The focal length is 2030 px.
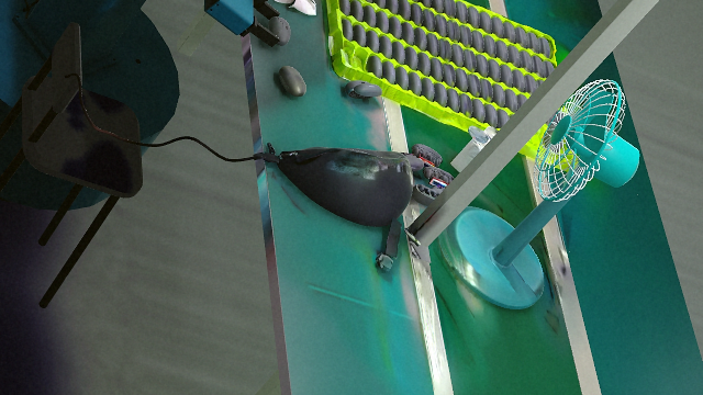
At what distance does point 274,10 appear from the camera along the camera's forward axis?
3.90 m

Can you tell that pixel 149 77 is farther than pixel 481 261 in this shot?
Yes

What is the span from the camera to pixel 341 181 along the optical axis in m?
3.64

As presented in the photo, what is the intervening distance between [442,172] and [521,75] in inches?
18.21

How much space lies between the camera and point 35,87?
3.92 meters

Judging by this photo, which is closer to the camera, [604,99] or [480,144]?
[604,99]

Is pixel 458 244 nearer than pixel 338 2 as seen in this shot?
Yes

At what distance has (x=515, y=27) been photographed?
14.415 ft

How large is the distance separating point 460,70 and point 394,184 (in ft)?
1.70

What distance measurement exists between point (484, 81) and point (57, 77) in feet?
2.96

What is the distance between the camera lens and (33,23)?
4.25m

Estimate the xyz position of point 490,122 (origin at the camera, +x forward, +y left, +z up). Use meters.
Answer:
(4.092, -0.280, 0.152)

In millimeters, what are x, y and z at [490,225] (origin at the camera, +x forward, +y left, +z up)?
(3879, -265, -54)

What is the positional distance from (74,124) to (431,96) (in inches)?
27.71

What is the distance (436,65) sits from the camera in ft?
13.46

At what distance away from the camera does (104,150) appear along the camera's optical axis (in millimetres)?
3931

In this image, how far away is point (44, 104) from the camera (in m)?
3.92
